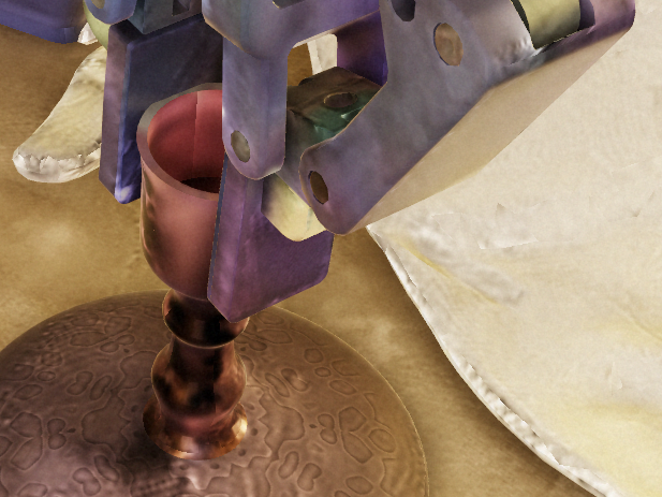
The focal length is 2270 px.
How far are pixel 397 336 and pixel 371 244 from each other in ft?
0.090

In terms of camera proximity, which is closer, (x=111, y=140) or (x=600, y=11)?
(x=600, y=11)

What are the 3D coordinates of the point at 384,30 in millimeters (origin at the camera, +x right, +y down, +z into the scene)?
(7, -30, 308)

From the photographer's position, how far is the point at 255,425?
43.7cm

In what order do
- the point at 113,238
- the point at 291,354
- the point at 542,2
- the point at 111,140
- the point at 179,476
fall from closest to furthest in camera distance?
the point at 542,2 < the point at 111,140 < the point at 179,476 < the point at 291,354 < the point at 113,238

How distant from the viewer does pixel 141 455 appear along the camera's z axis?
42.9cm

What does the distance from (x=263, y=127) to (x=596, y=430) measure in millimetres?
134

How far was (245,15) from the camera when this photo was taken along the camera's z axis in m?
0.329

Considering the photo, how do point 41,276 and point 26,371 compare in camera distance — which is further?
point 41,276

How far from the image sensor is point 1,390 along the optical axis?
1.461 feet

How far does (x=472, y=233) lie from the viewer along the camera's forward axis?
0.472 m

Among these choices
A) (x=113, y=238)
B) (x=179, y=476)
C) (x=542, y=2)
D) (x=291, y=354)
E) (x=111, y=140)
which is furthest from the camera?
(x=113, y=238)

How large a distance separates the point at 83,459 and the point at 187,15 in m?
0.095

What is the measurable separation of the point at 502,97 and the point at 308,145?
0.051 m

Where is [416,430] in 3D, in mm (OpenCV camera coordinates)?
(17, 37, 458)

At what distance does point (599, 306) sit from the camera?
46.5 centimetres

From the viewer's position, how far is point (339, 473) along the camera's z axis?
0.436 metres

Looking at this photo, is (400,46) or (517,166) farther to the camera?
(517,166)

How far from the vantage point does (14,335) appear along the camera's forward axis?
46.8 cm

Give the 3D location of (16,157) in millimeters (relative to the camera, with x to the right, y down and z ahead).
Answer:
(-66, -19, 473)

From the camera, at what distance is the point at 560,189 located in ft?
1.547

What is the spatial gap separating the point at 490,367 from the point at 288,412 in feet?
0.143

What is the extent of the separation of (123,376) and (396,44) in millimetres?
154
